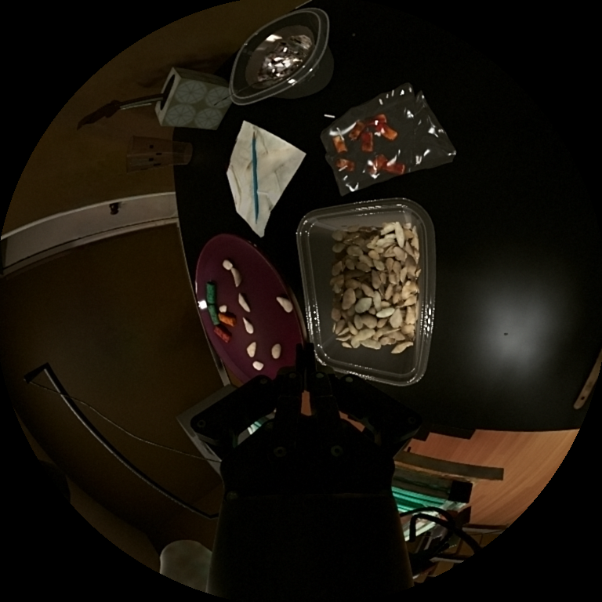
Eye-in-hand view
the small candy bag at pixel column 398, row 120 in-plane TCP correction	9.7 centimeters right and 22.5 centimeters up
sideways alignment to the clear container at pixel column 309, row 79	0.7 centimeters right
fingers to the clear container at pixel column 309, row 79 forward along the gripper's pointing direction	9.6 centimeters
